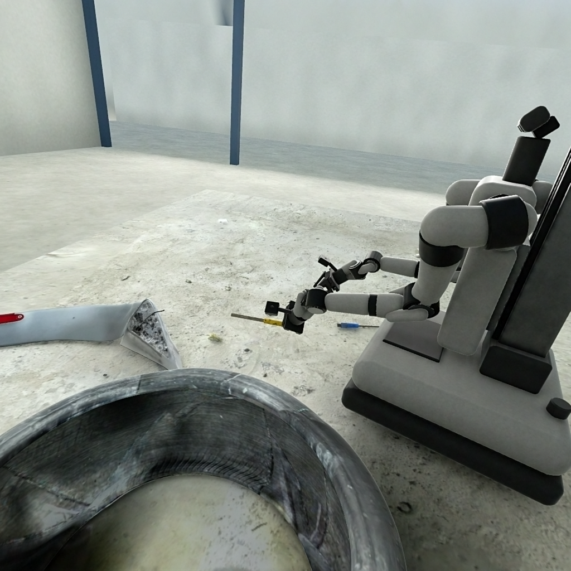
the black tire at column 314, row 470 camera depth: 68.2 centimetres
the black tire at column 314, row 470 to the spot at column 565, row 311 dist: 63.2 centimetres
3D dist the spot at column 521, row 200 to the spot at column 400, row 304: 37.1 centimetres
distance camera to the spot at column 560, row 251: 71.1 centimetres
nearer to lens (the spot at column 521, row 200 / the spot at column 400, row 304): the spot at column 521, row 200
